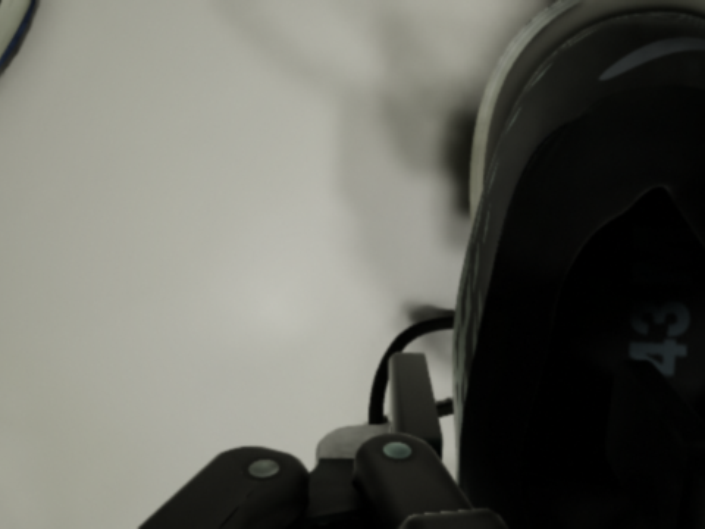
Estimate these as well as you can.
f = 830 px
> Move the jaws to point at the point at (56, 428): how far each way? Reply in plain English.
Adjust 0.143 m to the left and 0.070 m down.
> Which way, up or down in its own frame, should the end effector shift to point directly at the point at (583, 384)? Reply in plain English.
In the gripper's own frame, pointing straight at the point at (583, 384) requires the gripper to move down.
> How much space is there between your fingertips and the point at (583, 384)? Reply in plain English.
Looks like 0.065 m.
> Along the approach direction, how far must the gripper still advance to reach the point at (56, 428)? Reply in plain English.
Something like 0.128 m.
